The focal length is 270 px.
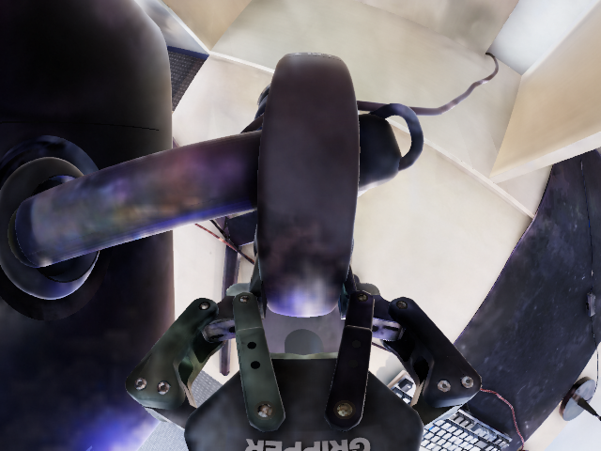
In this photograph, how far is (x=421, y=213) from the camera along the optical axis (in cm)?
39.2

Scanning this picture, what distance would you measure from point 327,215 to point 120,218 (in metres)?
0.10

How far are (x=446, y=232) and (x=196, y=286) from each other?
45.1 cm

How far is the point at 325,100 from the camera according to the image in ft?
0.37

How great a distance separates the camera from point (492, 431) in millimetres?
324

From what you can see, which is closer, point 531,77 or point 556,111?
point 556,111

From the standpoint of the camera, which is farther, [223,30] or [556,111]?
[223,30]

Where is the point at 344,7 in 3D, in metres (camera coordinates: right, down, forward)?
(0.087, -0.431, 0.402)

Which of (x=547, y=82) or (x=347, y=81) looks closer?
(x=347, y=81)

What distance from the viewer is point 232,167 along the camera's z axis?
12.0cm

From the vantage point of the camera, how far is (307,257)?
0.12 meters

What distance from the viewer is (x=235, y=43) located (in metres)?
0.45

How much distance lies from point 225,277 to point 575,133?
1.718ft

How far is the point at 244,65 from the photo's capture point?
456 millimetres

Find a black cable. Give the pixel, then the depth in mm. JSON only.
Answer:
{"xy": [462, 97], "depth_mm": 200}

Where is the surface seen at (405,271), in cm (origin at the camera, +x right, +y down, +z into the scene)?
(16.6, 7.2, 39.7)

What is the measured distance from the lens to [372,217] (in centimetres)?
40.8

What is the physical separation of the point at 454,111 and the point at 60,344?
1.857 feet
